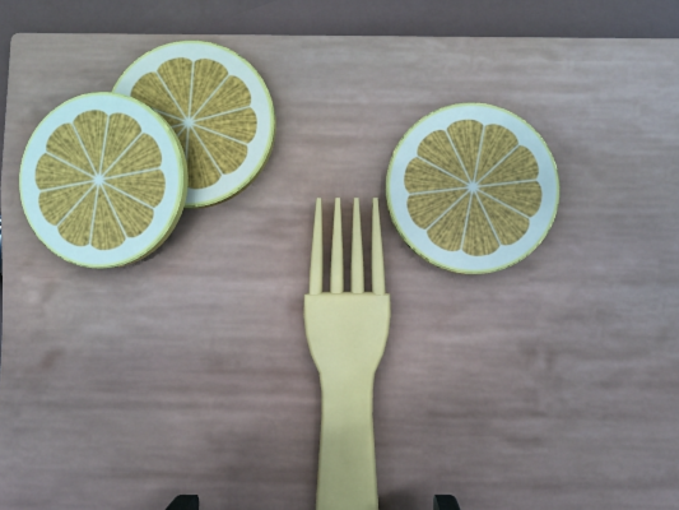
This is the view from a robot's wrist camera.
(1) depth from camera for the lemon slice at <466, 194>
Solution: 155mm
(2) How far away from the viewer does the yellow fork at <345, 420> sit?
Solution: 151mm
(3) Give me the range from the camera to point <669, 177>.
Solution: 156mm
